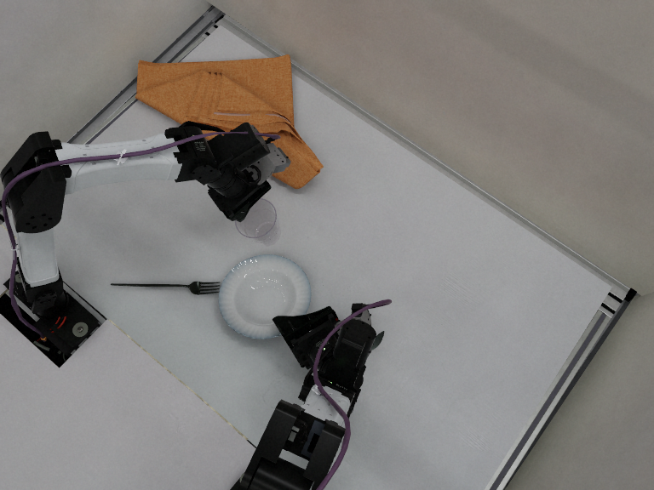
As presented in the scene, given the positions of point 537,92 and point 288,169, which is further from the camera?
point 288,169

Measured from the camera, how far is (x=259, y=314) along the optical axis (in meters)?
1.278

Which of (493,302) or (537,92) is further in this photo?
(493,302)

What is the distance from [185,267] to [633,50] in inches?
35.14

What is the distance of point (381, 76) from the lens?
4.524 feet

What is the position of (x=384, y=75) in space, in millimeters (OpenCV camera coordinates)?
(121, -358, 1369)

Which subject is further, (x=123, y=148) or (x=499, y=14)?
(x=499, y=14)

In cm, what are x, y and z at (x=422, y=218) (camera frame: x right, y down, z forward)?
(20.4, -5.7, 138.1)

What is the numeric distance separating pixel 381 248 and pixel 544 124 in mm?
404

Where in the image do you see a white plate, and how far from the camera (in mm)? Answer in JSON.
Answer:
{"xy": [249, 289], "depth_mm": 1302}

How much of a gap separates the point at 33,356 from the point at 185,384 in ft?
0.980

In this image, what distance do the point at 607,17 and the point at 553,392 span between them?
69.8 centimetres

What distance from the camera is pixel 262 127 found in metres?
1.428

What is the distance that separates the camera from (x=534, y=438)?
3.997 feet

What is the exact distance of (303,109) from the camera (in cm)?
149.1

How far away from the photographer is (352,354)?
102.4 centimetres

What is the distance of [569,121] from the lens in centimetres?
110.8

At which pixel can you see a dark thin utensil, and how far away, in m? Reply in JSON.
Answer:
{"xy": [195, 285], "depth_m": 1.309}

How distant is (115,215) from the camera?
1.375 m
